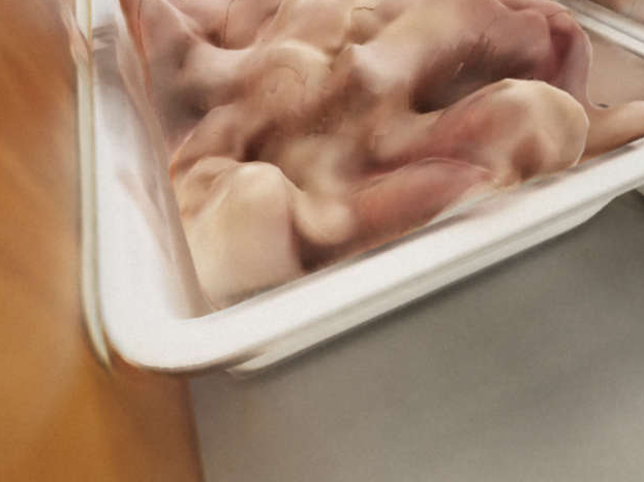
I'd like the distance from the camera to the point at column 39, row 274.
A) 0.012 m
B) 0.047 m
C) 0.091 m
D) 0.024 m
C
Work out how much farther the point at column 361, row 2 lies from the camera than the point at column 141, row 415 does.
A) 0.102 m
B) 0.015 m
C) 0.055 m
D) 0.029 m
D
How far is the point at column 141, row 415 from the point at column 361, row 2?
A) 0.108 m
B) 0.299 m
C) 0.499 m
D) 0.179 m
D
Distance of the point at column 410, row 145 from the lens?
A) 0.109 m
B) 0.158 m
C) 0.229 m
B
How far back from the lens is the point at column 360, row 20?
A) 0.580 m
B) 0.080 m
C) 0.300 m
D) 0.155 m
D
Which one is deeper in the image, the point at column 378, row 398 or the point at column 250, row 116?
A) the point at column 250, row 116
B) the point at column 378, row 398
B
